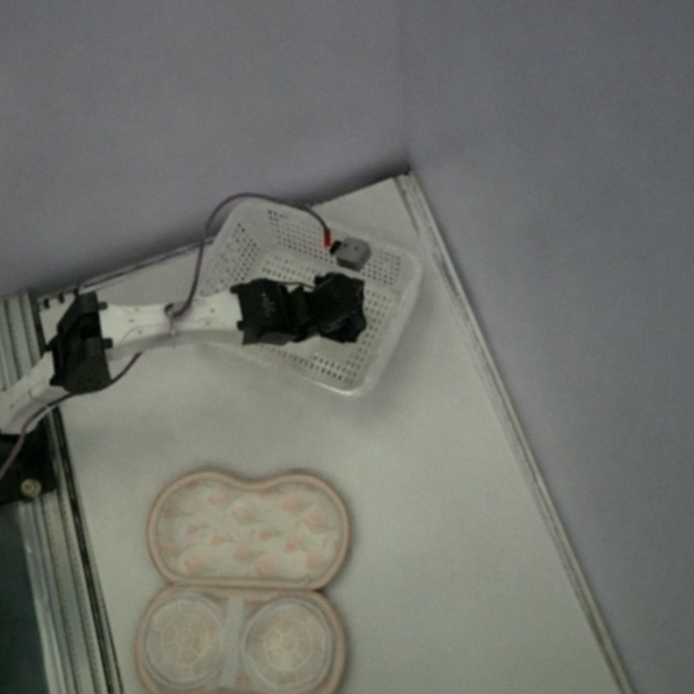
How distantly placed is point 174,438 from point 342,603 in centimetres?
39.3

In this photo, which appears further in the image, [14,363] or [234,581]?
[14,363]

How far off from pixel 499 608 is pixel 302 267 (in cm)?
66.0

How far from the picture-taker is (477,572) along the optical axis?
1.120 metres

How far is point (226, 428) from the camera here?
4.081ft

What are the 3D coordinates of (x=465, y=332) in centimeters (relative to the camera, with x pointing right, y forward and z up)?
(20.2, 126.7, 2.5)

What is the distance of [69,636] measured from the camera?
45.82 inches

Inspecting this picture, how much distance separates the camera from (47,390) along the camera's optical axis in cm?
101.6

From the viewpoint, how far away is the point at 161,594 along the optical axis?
3.732 feet

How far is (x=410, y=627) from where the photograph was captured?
1.104m

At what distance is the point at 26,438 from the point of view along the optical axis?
3.762 feet

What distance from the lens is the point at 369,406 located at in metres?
1.229

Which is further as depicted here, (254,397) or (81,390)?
(254,397)

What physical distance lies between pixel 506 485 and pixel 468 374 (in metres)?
0.190

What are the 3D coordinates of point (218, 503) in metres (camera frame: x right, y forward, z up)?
(-0.208, 1.188, -0.254)

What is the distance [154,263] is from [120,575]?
1.926 feet
